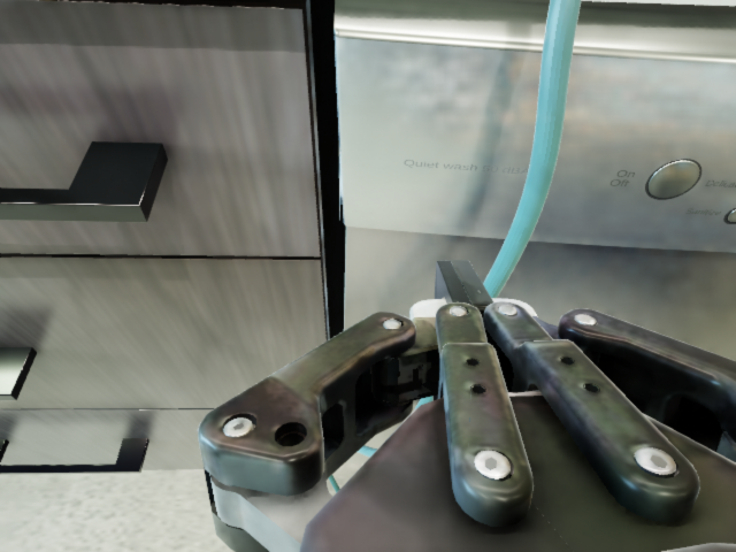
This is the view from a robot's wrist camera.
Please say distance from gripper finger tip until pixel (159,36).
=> 14.6 cm.
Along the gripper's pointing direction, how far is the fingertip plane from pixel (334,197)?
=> 16.4 cm.
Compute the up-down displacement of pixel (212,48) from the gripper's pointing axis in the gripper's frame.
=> Up 7.9 cm.
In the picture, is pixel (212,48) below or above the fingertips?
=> Above.
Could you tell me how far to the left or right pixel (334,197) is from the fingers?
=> Left 4.9 cm.
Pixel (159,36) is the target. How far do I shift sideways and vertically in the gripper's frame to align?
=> Left 10.8 cm, then up 8.3 cm.
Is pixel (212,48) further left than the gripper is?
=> Yes.
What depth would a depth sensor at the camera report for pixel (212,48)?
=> 18.8 cm.
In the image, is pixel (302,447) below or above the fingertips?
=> Below.
